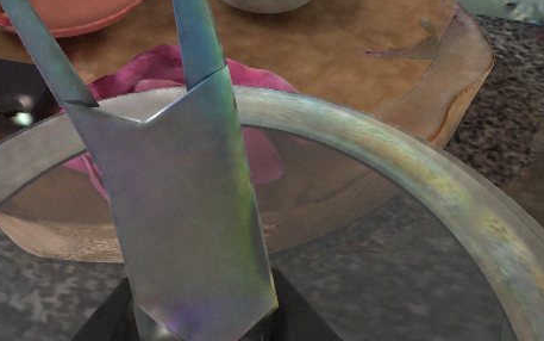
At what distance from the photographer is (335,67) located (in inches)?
17.21

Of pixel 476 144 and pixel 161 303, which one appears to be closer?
pixel 161 303

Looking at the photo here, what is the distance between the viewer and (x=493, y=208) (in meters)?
0.17

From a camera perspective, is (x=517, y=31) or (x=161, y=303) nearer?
(x=161, y=303)

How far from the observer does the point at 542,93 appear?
55.5cm

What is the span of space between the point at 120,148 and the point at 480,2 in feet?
2.08

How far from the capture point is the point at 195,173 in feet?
0.28

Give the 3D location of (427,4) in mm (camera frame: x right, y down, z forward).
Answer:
(153, -164, 505)

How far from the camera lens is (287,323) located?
0.08 meters

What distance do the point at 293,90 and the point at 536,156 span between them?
291 millimetres

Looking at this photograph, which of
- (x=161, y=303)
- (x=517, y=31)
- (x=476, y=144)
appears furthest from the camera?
(x=517, y=31)

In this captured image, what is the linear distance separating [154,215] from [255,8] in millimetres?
396

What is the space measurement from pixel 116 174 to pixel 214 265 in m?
0.02

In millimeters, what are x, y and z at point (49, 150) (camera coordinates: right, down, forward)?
(-73, -6, 155)

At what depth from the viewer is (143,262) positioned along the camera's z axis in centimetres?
8.0

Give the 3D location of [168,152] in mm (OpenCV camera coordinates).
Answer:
(-19, -3, 87)

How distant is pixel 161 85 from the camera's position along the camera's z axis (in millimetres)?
312

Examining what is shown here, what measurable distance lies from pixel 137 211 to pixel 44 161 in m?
0.09

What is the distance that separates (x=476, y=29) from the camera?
487 mm

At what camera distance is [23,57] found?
1.352ft

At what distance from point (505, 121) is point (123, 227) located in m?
0.52

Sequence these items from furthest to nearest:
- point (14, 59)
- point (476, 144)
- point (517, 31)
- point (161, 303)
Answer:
point (517, 31), point (476, 144), point (14, 59), point (161, 303)
